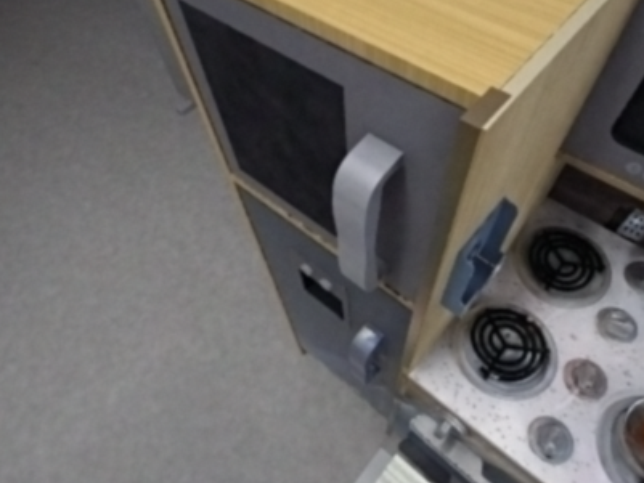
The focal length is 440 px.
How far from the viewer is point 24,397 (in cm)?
123.9

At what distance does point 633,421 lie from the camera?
513 mm

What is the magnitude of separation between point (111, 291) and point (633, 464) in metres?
1.353

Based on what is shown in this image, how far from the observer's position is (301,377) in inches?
47.11

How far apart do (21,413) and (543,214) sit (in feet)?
4.492

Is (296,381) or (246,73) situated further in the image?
(296,381)

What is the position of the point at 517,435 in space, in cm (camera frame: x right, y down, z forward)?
(24.3, 24.1, 53.4)

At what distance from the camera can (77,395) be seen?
122.7cm

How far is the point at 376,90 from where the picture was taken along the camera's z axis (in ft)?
0.864

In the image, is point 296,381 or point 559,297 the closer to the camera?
point 559,297

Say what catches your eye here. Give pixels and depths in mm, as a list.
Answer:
- freezer door (286, 137): 386 mm

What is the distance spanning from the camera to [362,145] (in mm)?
294

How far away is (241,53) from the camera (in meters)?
0.342

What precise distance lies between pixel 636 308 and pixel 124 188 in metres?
1.549

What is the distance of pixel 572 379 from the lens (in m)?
0.555

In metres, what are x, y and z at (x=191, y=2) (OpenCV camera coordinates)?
(-0.099, -0.183, 0.342)

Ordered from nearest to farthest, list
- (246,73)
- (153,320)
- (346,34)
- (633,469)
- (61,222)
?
1. (346,34)
2. (246,73)
3. (633,469)
4. (153,320)
5. (61,222)

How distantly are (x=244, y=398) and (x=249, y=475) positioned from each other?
184 millimetres
